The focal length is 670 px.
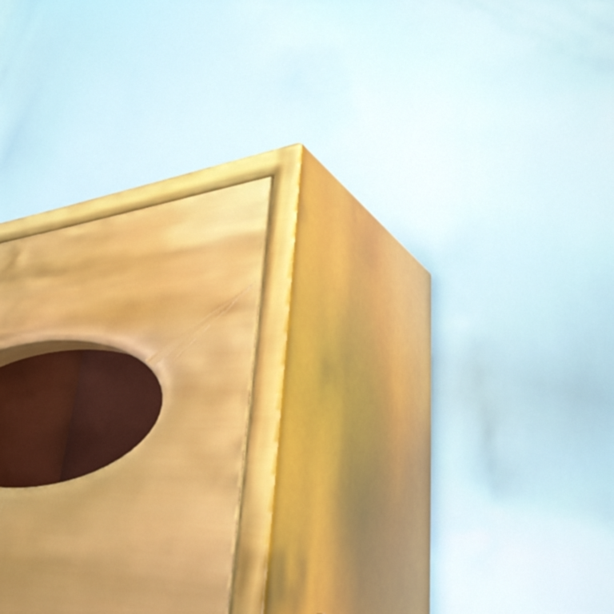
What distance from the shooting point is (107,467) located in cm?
15.3

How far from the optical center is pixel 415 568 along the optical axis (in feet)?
0.598

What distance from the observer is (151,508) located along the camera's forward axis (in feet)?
0.469

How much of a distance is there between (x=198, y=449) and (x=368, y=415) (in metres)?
0.047

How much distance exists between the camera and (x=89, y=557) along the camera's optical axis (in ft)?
0.482

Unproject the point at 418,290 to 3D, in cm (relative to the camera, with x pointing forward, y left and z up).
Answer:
(21.0, -3.5, 0.5)

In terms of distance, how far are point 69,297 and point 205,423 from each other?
0.062 m

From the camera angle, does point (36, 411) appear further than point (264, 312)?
Yes

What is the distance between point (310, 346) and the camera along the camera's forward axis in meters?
0.148

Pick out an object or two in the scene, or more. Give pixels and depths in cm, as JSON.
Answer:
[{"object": "wooden tissue box", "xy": [358, 286], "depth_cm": 17.2}]

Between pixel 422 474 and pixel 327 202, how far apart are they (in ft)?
0.278

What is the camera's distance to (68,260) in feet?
0.609

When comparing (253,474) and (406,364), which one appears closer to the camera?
(253,474)

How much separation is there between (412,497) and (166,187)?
107 mm

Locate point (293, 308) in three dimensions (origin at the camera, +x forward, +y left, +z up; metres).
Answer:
(0.143, 0.003, 0.000)

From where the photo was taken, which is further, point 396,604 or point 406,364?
point 406,364

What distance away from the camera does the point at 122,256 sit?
175 millimetres

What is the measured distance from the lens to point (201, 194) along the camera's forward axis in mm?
167
